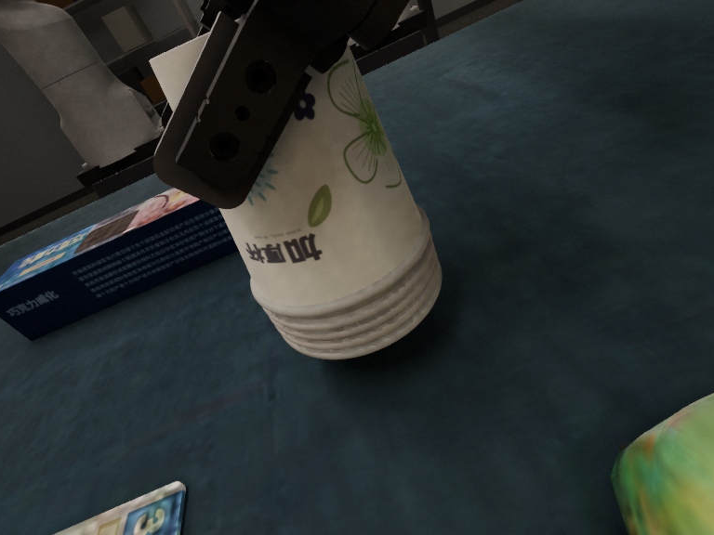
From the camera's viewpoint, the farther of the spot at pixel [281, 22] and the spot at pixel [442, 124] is the spot at pixel [442, 124].
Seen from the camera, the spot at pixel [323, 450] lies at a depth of 150 mm.
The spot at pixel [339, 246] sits 117 mm from the camera.
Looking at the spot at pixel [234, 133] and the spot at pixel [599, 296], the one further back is the spot at pixel [599, 296].
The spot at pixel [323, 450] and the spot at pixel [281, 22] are 139 mm apart.
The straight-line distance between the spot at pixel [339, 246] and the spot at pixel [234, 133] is 46 mm.
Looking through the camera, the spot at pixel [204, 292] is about 270 mm away.
